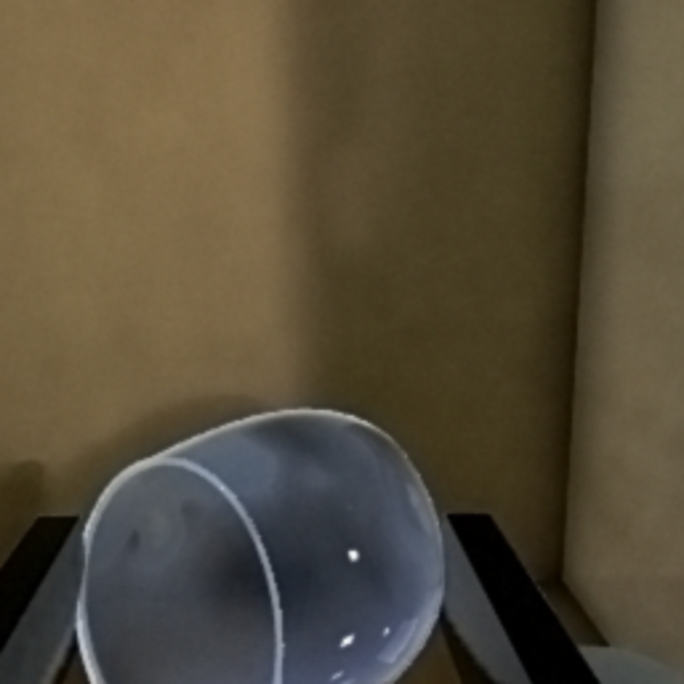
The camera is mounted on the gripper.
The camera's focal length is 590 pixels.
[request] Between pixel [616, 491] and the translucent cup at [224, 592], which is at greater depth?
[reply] pixel [616, 491]
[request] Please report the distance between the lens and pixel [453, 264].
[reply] 14.2cm
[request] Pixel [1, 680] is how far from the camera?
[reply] 6.7cm
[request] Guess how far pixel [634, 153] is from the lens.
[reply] 12.3cm
